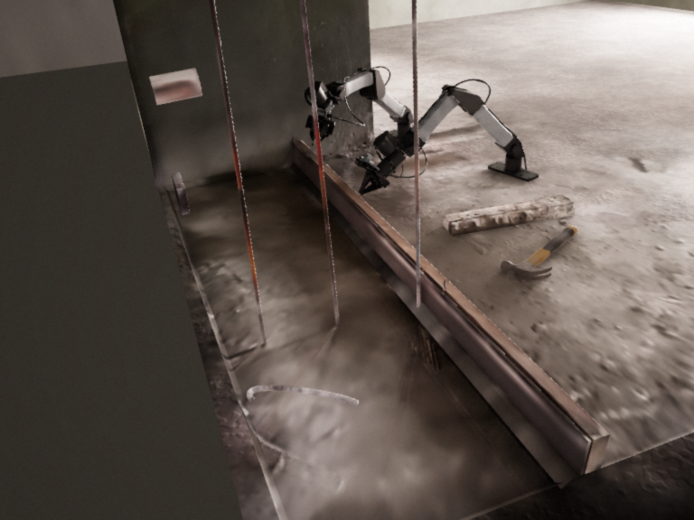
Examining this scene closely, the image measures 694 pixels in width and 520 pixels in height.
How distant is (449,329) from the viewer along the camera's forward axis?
57.48 inches

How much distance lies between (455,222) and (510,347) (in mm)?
715

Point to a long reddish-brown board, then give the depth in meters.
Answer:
(585, 446), 1.047 meters

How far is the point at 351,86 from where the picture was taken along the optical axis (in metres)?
2.33

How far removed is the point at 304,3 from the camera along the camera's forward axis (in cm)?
115.3

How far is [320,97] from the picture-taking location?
2.21 metres

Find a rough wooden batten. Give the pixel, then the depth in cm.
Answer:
(488, 221), 194.2 cm

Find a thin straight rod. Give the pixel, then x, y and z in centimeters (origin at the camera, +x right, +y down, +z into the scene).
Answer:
(417, 187), at (16.4, -17.1, 141.0)

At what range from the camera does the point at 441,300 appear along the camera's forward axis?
4.826 ft

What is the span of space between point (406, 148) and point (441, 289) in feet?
2.62

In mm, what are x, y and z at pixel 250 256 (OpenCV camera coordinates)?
(-220, -7, 1373)

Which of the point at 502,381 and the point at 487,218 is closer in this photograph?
the point at 502,381

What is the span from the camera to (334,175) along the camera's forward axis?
216.4 centimetres

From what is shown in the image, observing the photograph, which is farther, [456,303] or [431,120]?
[431,120]

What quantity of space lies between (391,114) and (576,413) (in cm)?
181.6

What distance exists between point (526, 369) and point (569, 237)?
0.77 m

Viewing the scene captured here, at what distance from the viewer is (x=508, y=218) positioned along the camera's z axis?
1948 mm

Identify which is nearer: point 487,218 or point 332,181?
point 487,218

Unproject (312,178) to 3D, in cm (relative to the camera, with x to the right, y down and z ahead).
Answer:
(-13.5, -31.8, 233.7)

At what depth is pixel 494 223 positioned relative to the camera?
1937 mm
